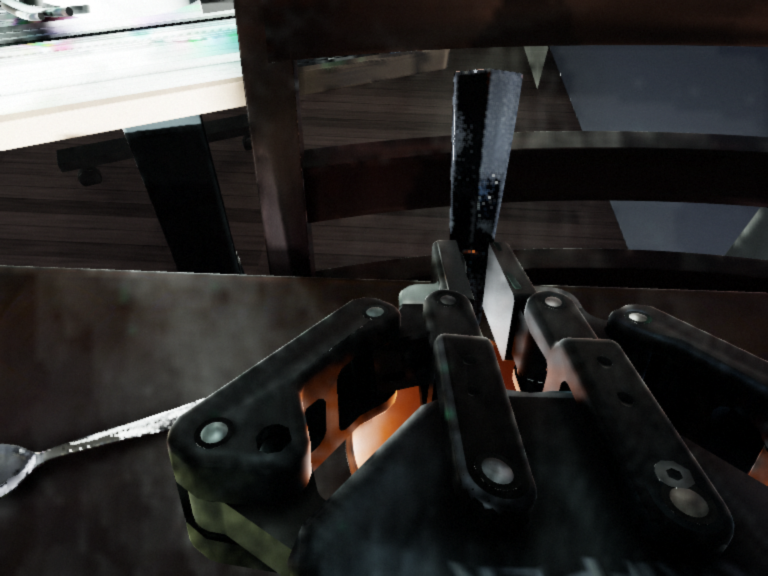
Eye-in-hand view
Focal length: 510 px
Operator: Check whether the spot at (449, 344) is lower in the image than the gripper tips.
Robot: Yes.
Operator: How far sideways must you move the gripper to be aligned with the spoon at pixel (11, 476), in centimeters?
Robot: Approximately 19.7 centimeters left.
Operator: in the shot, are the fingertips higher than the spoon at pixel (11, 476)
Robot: Yes.
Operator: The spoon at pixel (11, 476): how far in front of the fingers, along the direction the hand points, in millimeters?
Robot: Estimated 12 millimeters.
